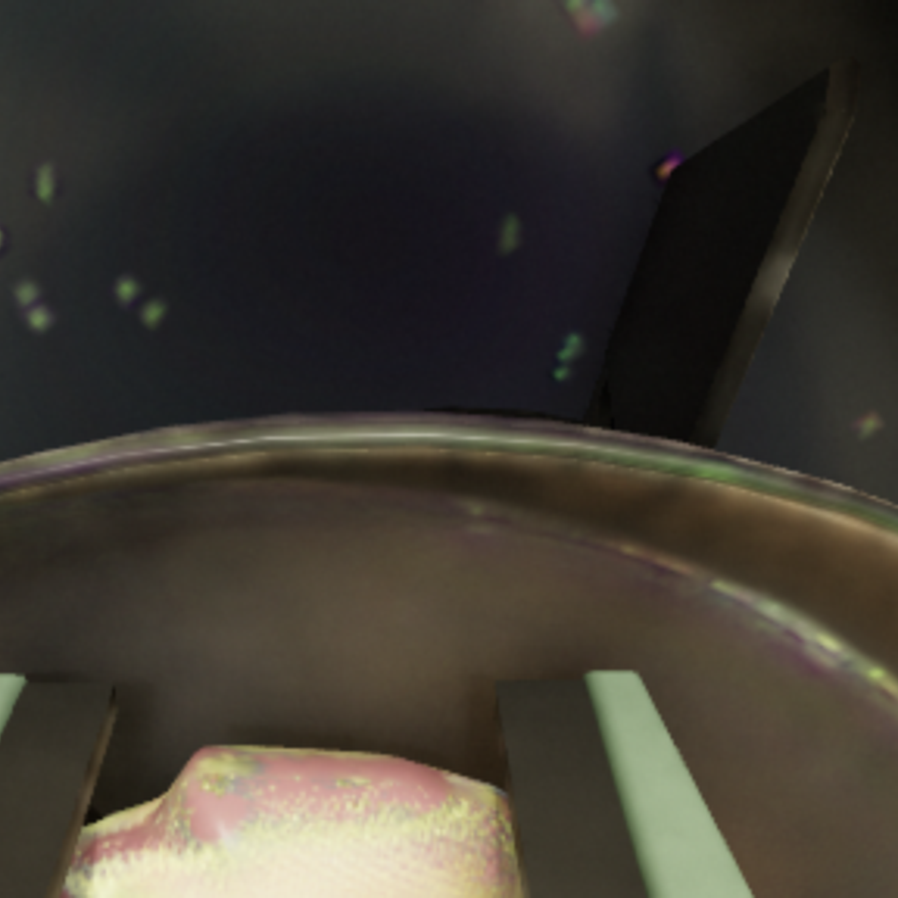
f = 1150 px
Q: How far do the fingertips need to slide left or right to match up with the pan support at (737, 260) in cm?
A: Right 4 centimetres
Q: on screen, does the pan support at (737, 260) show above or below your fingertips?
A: Above
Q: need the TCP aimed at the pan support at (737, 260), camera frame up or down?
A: Up
